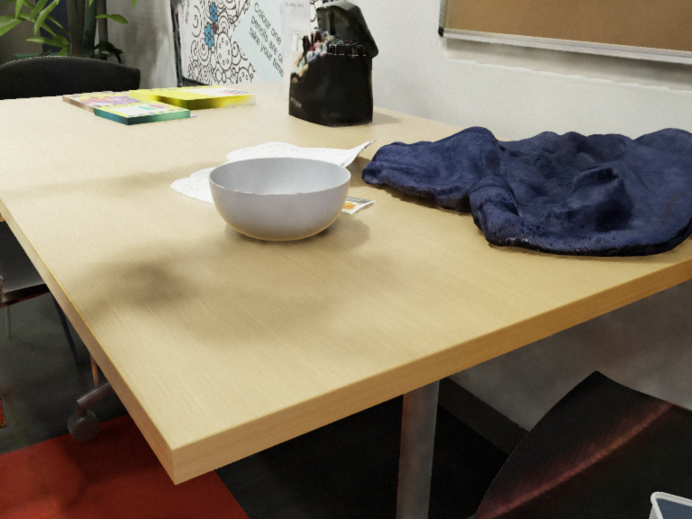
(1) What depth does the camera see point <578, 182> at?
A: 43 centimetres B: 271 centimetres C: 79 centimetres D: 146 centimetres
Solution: C
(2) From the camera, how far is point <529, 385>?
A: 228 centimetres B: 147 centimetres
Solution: B
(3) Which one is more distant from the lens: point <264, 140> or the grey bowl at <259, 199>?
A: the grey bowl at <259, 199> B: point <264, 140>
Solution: B
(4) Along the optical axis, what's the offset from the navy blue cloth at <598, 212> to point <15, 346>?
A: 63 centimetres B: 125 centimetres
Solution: B
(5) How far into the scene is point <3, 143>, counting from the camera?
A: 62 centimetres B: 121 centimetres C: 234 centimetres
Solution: B
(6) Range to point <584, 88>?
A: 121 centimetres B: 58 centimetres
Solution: A
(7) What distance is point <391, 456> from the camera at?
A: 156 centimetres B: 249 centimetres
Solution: A
